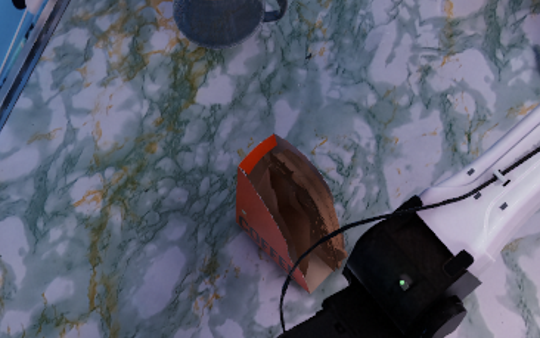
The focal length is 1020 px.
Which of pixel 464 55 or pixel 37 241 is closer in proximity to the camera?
pixel 37 241

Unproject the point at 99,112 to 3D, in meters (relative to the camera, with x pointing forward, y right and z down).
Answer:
(1.174, -0.195, -0.064)

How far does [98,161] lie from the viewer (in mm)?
1142

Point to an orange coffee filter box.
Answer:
(254, 211)

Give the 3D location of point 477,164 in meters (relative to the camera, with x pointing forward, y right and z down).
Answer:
(0.705, 0.142, -0.003)

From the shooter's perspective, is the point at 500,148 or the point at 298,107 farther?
the point at 298,107

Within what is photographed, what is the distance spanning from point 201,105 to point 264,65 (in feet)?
0.29

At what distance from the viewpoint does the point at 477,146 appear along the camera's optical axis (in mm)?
1131

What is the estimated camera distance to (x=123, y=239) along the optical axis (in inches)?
43.03

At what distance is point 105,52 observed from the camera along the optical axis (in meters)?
1.22

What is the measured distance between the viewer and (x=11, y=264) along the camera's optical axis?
42.67 inches

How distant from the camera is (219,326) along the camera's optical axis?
104.0 cm

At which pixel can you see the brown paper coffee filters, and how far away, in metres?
(291, 219), 1.030 metres

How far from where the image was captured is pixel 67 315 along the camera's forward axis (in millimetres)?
1053

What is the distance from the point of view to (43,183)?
1.13 meters

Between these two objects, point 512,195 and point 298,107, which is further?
point 298,107

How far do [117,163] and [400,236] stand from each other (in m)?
0.51

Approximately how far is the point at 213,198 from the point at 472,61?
0.34 metres

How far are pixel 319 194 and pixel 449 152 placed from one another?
0.624ft
